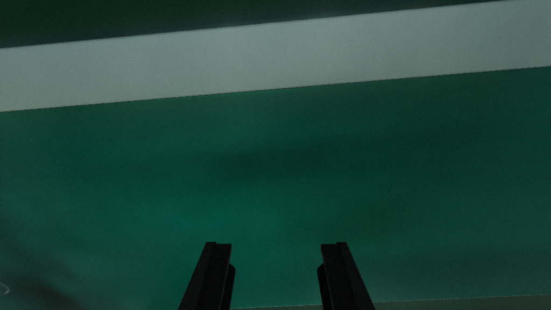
**Give the lateral move that would center the gripper on point <66, 273>.**
Approximately 255 mm left.

**What is the two-direction offset between the gripper axis and point <477, 296>?**
269 mm right and 215 mm down.

**Am I to the right of point <167, 174>, meaning I should slide left?**
yep

